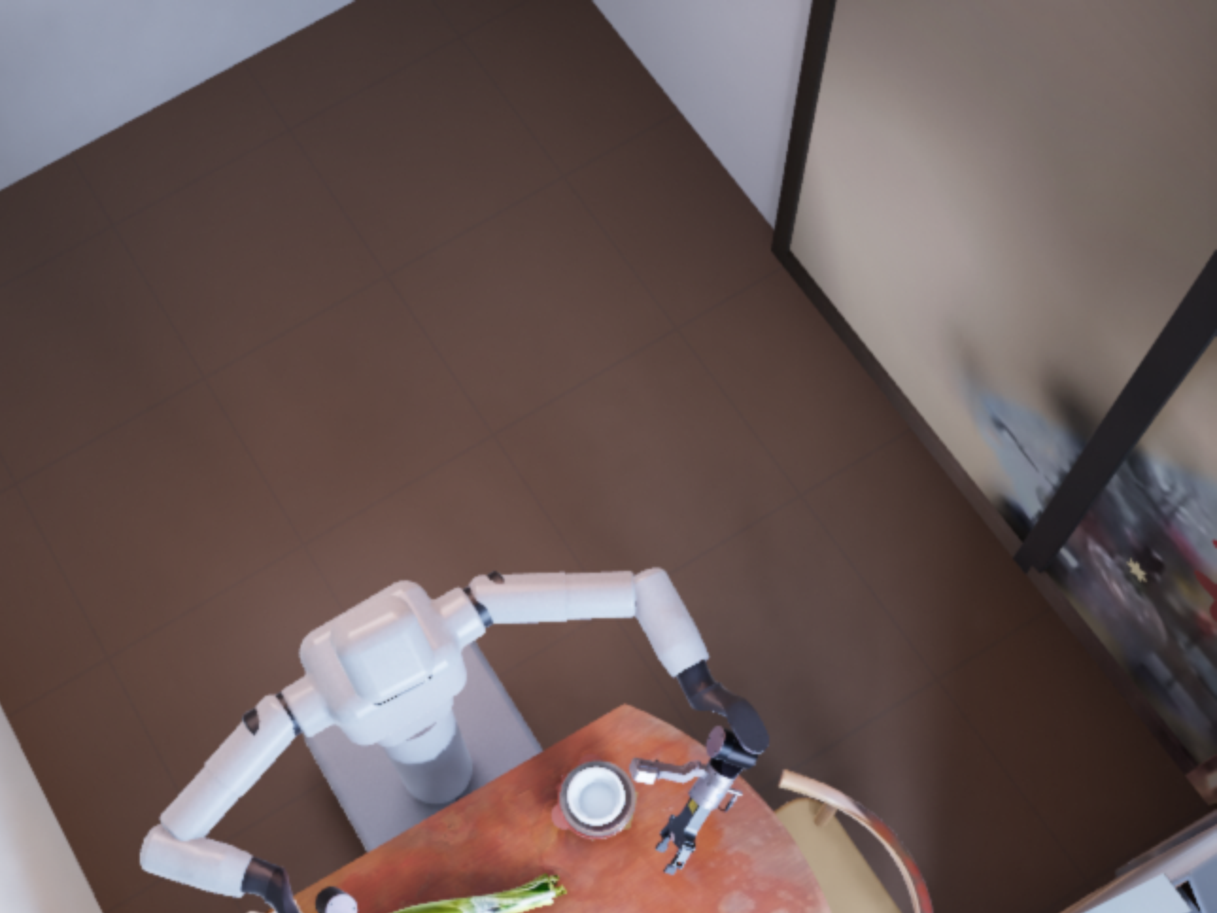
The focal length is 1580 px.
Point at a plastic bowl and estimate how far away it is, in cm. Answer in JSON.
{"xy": [588, 804], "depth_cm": 317.3}
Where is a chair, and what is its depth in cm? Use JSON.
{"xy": [851, 900], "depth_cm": 341.4}
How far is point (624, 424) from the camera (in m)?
4.345
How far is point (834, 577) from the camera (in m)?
4.144
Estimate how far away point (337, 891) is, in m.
2.799
